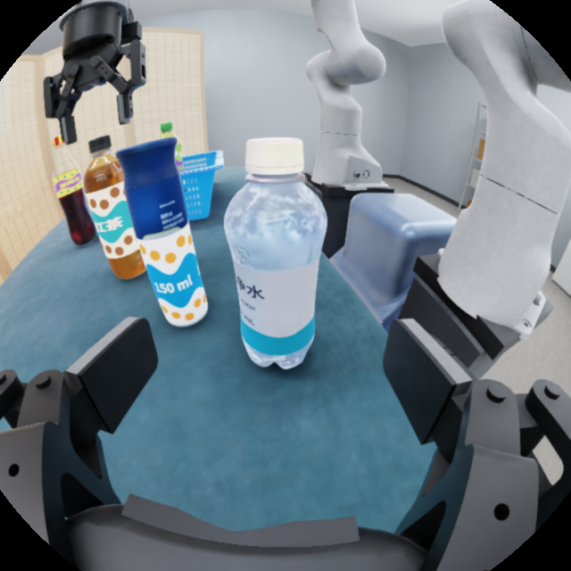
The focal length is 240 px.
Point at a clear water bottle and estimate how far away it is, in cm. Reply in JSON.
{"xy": [256, 227], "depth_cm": 11.3}
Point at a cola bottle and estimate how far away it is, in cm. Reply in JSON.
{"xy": [65, 171], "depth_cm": 28.7}
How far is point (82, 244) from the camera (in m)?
0.385
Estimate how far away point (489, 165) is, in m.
0.163
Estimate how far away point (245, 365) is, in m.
0.195
